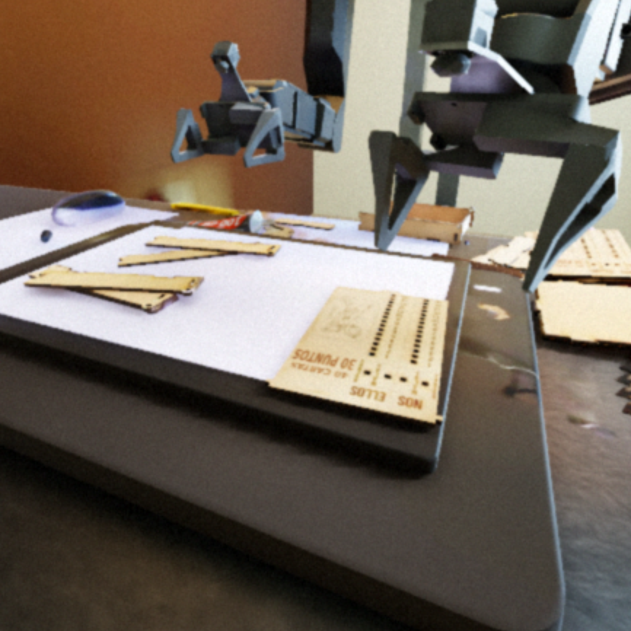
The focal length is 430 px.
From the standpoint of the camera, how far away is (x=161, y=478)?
7.71 inches

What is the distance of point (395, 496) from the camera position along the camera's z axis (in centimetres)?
19.1

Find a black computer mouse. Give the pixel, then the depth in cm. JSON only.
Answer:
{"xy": [85, 203], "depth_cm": 57.8}

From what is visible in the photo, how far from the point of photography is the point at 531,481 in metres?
0.20

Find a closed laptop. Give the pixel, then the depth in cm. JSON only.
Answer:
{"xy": [356, 433], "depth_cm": 20.7}

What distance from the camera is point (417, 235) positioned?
0.54m

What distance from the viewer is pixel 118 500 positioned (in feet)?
0.69

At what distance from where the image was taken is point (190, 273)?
365 mm

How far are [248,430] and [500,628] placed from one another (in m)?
0.12

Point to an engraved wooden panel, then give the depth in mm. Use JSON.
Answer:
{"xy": [350, 362], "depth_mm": 247}

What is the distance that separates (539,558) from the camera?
169 millimetres

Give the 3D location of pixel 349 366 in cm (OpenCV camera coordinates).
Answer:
(1.8, 2.7, 24.4)

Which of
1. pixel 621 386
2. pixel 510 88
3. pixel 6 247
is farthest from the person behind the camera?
pixel 6 247

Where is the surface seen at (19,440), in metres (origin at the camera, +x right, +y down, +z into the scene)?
(-0.150, 0.062, 0.223)

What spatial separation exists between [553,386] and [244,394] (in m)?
0.20

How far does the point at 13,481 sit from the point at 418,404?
0.20m

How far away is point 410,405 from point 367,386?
2.4 centimetres

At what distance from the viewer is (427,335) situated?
27.3 centimetres

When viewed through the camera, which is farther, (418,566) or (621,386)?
(621,386)

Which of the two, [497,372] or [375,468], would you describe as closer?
[375,468]
